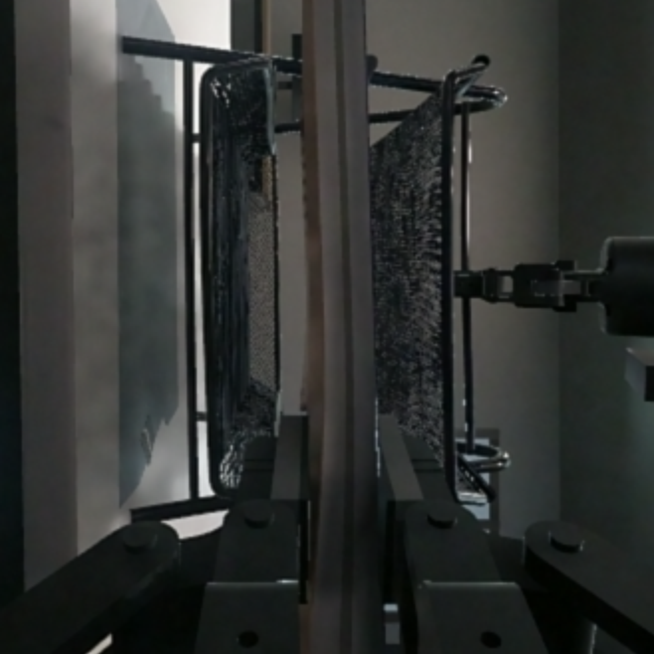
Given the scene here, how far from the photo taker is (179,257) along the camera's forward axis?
556 millimetres

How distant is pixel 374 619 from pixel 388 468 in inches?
1.19

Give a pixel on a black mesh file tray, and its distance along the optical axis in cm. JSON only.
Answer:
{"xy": [223, 160], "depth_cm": 40.7}

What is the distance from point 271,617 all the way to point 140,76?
15.64 inches

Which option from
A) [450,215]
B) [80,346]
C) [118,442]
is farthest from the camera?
[118,442]

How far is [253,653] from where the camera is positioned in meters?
0.072

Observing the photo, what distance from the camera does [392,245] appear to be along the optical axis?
1.471 feet

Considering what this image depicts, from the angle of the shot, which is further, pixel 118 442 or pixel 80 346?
pixel 118 442

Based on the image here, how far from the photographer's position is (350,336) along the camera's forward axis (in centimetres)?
12.0

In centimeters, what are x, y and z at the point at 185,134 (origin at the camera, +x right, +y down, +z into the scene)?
(-8.6, -11.7, 37.1)

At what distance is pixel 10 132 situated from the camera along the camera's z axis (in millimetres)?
311

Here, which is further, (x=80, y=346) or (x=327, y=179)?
(x=80, y=346)

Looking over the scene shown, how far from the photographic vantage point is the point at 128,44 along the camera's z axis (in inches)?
13.70

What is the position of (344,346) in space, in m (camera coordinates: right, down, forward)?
(0.003, 0.004, 0.121)

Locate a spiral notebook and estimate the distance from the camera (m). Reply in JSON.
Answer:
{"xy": [346, 293], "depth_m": 0.120}

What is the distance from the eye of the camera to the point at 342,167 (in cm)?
11.7

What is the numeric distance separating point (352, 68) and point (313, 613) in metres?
0.105

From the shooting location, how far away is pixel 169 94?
1.649ft

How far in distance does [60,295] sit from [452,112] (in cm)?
21.3
